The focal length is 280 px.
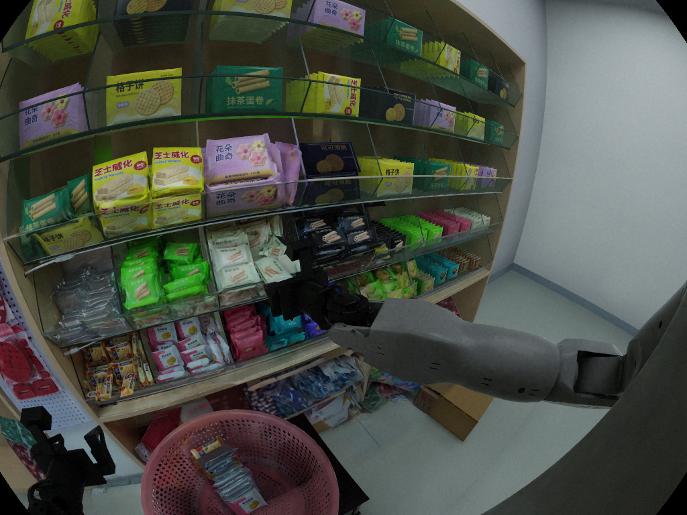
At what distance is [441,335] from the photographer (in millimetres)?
326

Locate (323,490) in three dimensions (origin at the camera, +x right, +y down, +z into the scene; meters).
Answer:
(-0.040, 0.459, 0.414)

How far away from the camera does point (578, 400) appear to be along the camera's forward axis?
257 mm

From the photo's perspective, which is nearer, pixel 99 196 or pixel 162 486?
pixel 99 196

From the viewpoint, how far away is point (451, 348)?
32.1 centimetres

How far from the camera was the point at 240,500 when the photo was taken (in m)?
0.40

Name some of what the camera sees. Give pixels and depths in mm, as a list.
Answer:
- pink plastic basket (147, 487): 313 mm
- dark biscuit packet (325, 159): 564 mm
- snack packet (237, 258): 559 mm

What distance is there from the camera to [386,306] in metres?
0.39

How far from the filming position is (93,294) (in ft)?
1.32

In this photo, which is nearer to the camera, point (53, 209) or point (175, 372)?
point (53, 209)

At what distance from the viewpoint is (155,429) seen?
58.7 centimetres

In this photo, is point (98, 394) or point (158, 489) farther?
point (98, 394)

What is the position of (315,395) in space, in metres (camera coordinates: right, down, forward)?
(-0.091, 0.451, 0.829)

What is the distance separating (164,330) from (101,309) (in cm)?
19.5

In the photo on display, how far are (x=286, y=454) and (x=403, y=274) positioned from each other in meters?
0.66

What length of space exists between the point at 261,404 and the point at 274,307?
18.40 inches

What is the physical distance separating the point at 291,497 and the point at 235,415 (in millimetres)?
232

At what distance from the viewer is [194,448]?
477 mm
